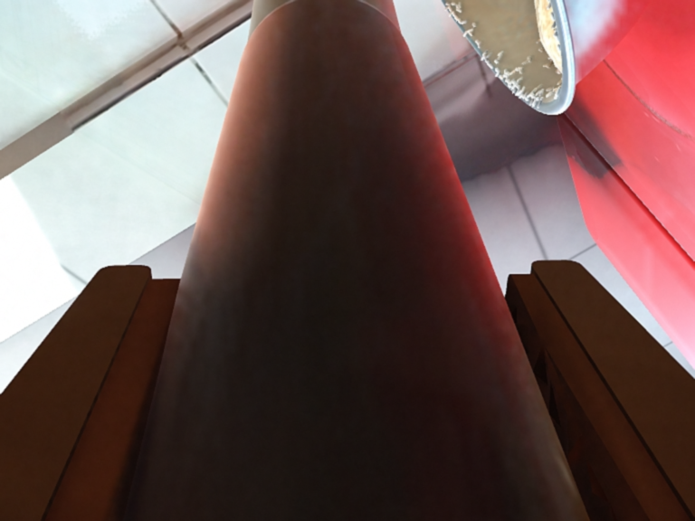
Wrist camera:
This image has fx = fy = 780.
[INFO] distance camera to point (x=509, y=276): 66 millimetres
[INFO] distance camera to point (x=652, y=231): 968 millimetres
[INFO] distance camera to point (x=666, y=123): 715 millimetres
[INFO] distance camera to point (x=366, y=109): 69 millimetres
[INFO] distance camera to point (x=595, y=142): 982 millimetres
